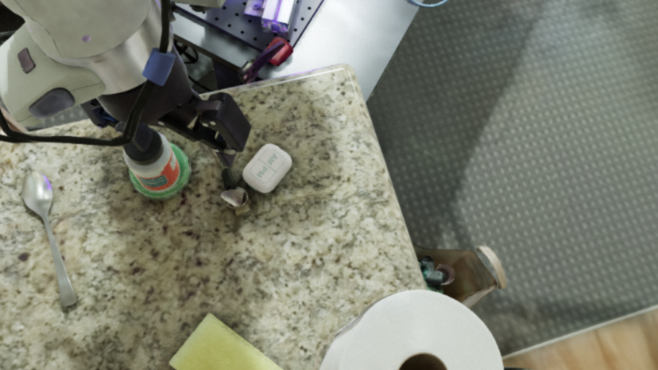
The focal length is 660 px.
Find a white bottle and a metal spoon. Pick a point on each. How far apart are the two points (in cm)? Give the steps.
White bottle: pixel (153, 180), depth ≈ 74.3 cm
Metal spoon: pixel (40, 195), depth ≈ 77.5 cm
Difference across the image ≈ 14.4 cm
Depth difference = 77.5 - 74.3 = 3.2 cm
Total distance = sqrt(difference across the image^2 + depth difference^2) = sqrt(14.4^2 + 3.2^2) = 14.8 cm
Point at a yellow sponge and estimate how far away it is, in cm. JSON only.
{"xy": [225, 356], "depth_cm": 73.1}
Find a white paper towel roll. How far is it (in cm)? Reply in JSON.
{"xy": [445, 368], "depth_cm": 50.4}
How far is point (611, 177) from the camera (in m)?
1.951
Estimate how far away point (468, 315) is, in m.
0.519
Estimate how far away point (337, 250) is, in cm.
80.8
